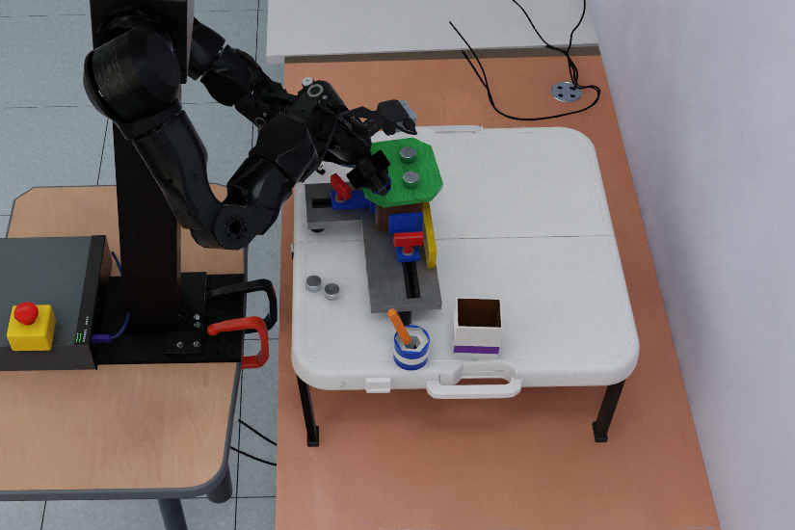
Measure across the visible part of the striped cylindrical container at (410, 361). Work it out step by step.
True span ≈ 6.8 cm
Edges: (409, 370), (413, 324)
Span in the image = √((413 - 409)² + (370 - 324)²) = 46 px
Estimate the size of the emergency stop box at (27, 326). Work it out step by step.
True span ≈ 7.3 cm
Edges: (8, 324), (53, 330)
Span in the image = √((53 - 8)² + (330 - 324)²) = 45 px
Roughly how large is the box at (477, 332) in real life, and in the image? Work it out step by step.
True span ≈ 9.1 cm
Edges: (477, 298), (477, 358)
Span in the image = 358 - 298 = 60 px
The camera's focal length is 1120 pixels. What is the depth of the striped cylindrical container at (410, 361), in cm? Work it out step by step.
Distance from the camera = focal length × true span / span in the image = 1120 × 6.8 / 46 = 165.6 cm
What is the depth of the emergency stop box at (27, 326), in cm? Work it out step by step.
Distance from the camera = focal length × true span / span in the image = 1120 × 7.3 / 45 = 181.7 cm
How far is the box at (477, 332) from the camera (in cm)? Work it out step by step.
Distance from the camera = focal length × true span / span in the image = 1120 × 9.1 / 60 = 169.9 cm
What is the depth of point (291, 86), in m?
2.403
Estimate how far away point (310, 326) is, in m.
1.719
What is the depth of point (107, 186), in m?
2.203
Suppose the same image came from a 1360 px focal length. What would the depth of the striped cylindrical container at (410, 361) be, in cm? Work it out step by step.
Distance from the camera = focal length × true span / span in the image = 1360 × 6.8 / 46 = 201.0 cm
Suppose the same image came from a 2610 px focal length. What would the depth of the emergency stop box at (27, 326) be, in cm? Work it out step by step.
Distance from the camera = focal length × true span / span in the image = 2610 × 7.3 / 45 = 423.4 cm
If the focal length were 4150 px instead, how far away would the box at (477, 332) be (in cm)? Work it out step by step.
Distance from the camera = focal length × true span / span in the image = 4150 × 9.1 / 60 = 629.4 cm
